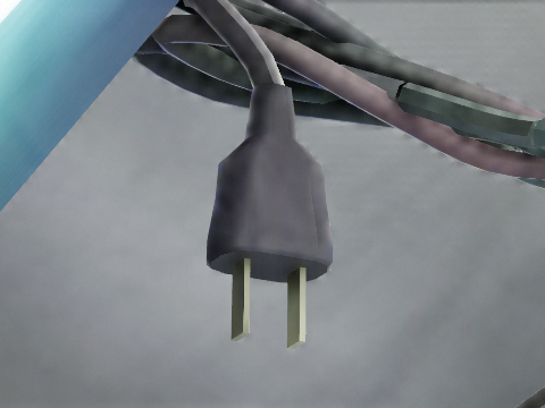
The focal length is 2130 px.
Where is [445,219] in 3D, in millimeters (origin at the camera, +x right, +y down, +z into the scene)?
(92, 8, 1131)

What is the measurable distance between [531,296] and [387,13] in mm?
190

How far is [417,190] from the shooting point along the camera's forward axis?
44.83 inches

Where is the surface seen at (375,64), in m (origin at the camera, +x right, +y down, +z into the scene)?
(0.023, -0.031, 0.476)

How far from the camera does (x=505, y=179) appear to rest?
3.761 ft

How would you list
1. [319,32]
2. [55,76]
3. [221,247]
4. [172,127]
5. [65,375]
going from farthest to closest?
[172,127]
[65,375]
[319,32]
[221,247]
[55,76]

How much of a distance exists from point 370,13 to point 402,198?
12.1cm

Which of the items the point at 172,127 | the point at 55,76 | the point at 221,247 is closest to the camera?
the point at 55,76

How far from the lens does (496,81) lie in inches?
46.37

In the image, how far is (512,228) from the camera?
1132 mm

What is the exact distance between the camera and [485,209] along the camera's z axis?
1.136 m

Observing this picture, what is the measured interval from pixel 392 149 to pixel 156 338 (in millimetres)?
172

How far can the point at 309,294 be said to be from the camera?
110.3cm

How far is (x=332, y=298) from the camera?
1.103 metres

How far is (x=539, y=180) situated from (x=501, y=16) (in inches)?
28.22

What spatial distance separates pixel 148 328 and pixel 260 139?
650mm

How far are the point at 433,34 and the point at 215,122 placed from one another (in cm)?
13.7

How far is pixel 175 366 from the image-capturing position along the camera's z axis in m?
1.077

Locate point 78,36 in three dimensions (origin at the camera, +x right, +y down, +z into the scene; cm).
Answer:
(-1.8, -1.5, 19.5)

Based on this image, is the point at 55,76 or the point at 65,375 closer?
the point at 55,76

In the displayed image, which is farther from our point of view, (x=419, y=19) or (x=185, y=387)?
(x=419, y=19)

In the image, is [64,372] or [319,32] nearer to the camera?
[319,32]

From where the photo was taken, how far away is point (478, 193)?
1141 millimetres
